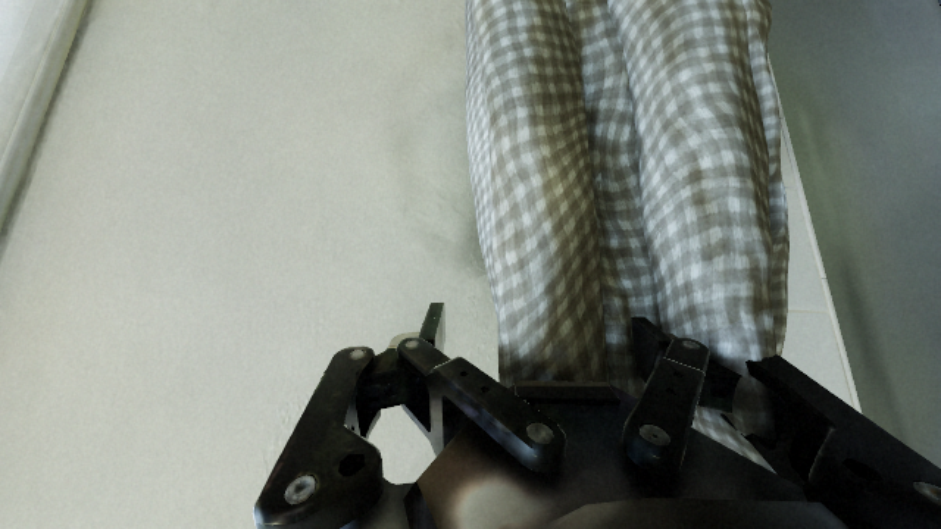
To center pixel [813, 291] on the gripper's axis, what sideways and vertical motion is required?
It's 24.5 cm right and 1.8 cm down in the gripper's frame.
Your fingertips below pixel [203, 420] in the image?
No.
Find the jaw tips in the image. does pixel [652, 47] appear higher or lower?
In the image, pixel [652, 47] appears higher than the jaw tips.
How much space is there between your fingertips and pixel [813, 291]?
25.7 cm in a straight line.
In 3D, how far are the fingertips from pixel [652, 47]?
My estimate: 13.9 cm.
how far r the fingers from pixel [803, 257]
approx 25.9 cm
